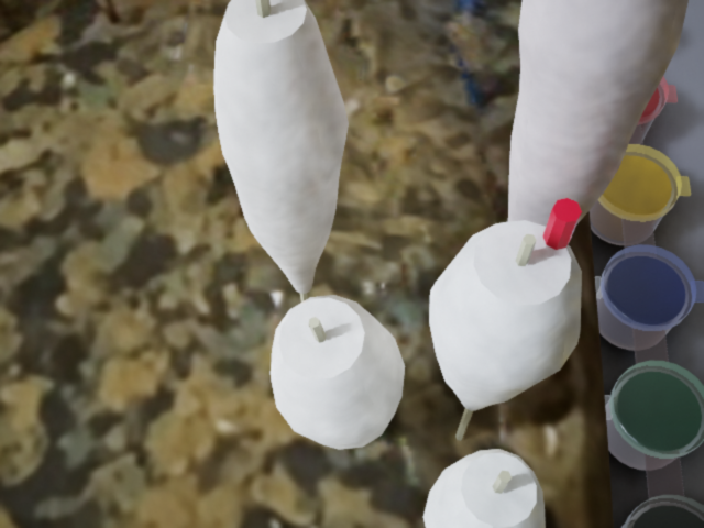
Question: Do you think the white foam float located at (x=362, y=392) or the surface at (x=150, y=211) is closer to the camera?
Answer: Between the white foam float located at (x=362, y=392) and the surface at (x=150, y=211), the one closer to the camera is the white foam float located at (x=362, y=392).

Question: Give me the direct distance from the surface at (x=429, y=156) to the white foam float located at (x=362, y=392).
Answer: Measured point to point, the surface at (x=429, y=156) and the white foam float located at (x=362, y=392) are 0.091m apart.

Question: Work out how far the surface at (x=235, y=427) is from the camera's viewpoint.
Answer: The z-distance from the camera to the surface at (x=235, y=427) is 0.164m.

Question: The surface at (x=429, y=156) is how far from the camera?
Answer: In camera coordinates, the surface at (x=429, y=156) has a depth of 0.195m.

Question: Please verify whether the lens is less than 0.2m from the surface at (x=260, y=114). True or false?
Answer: true

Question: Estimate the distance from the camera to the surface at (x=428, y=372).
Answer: The range from the camera to the surface at (x=428, y=372) is 0.169m.

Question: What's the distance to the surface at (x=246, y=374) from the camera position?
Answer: From the viewpoint of this photo, the surface at (x=246, y=374) is 0.170m away.

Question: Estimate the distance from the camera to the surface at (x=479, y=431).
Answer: Looking through the camera, the surface at (x=479, y=431) is about 0.162m away.

